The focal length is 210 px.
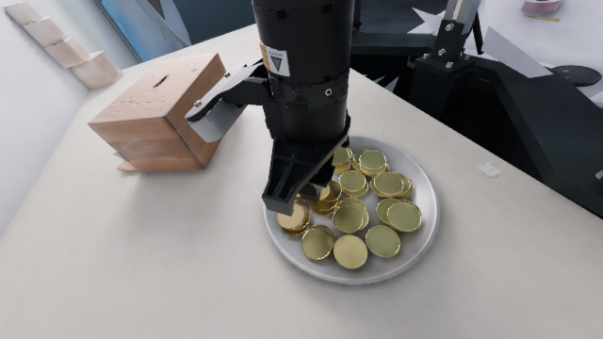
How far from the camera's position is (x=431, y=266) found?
19.8 centimetres

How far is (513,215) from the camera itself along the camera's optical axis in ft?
0.708

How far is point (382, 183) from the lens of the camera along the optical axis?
0.250m

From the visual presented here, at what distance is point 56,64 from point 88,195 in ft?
1.748

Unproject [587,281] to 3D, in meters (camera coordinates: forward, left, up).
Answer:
(0.173, -0.238, -0.093)

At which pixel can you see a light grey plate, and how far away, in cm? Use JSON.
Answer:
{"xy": [408, 164], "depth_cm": 26.4}

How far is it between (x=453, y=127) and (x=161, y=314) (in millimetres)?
661

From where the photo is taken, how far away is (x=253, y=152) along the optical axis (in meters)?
0.349

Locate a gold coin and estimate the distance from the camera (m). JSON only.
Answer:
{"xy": [382, 215], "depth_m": 0.229}

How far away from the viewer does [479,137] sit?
47.5 centimetres

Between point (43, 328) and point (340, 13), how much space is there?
403mm

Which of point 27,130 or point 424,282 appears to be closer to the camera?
point 424,282

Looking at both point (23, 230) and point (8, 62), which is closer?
point (23, 230)

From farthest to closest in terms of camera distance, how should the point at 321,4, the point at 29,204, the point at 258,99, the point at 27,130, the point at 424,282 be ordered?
1. the point at 27,130
2. the point at 29,204
3. the point at 424,282
4. the point at 258,99
5. the point at 321,4

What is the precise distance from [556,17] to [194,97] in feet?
2.498

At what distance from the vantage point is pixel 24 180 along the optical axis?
0.383 metres

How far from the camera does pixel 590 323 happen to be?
0.516 ft

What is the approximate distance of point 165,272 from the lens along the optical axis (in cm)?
23.9

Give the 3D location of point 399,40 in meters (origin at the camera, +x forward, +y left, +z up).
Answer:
(0.477, -0.226, 0.295)

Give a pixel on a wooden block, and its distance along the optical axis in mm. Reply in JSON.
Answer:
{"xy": [51, 32], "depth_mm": 554}
